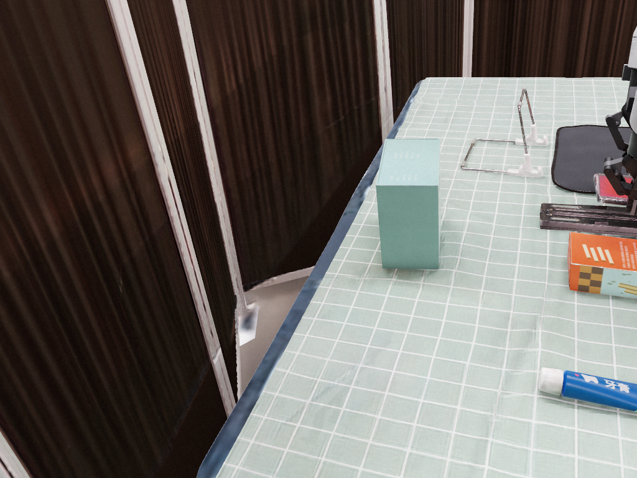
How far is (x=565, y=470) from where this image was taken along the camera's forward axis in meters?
0.67

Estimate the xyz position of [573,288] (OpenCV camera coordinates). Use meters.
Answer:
(0.387, 0.075, 0.905)

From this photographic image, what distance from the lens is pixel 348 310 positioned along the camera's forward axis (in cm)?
92.7

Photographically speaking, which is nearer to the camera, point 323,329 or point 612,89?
point 323,329

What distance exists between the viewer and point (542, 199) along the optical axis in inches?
44.14

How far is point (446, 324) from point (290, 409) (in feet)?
0.87

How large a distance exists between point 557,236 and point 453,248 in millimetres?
181

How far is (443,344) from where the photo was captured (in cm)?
84.5

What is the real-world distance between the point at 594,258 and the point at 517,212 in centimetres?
22.9

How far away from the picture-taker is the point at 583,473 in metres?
0.66

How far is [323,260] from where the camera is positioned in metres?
1.04

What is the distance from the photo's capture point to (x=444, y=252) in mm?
1018

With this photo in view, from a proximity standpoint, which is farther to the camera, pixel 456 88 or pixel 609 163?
pixel 456 88

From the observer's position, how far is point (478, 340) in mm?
845

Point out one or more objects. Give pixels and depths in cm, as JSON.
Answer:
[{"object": "black folded laptop stand", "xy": [605, 223], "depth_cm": 101.5}, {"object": "wire stand", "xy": [527, 170], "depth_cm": 119.1}, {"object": "orange box", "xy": [599, 271], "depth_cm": 87.6}, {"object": "teal box", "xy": [415, 226], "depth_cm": 94.6}]

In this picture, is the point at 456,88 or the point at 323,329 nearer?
the point at 323,329

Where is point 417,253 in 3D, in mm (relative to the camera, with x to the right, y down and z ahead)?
(162, 24, 974)

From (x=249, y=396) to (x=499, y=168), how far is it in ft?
2.40
